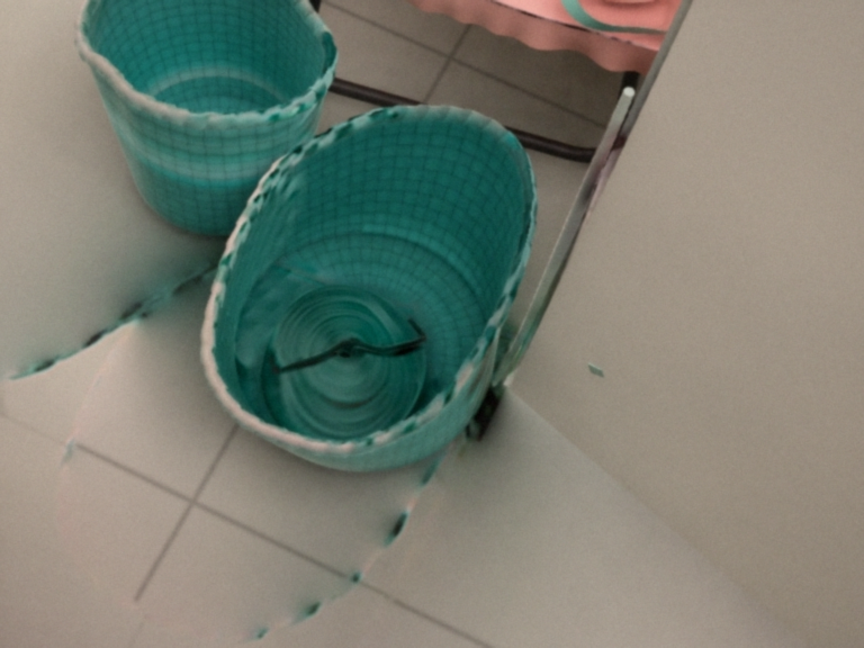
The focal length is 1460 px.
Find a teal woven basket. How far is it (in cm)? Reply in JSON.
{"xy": [447, 213], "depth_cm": 151.7}
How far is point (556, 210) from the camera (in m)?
1.60
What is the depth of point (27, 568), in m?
1.37
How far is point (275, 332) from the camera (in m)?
1.46
